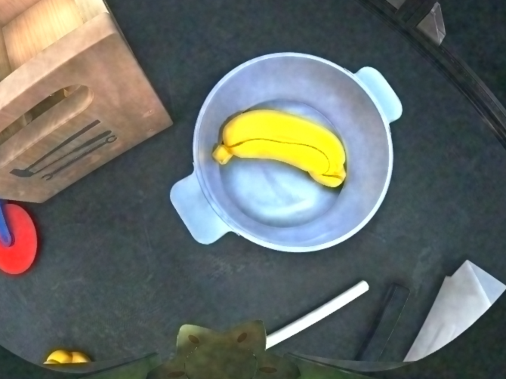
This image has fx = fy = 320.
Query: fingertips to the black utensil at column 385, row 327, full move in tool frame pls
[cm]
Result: 13 centimetres right, 7 centimetres down, 8 centimetres forward
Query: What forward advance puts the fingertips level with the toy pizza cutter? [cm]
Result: Approx. 12 centimetres
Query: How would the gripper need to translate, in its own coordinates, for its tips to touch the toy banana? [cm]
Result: 4 centimetres right, 7 centimetres up, 11 centimetres forward
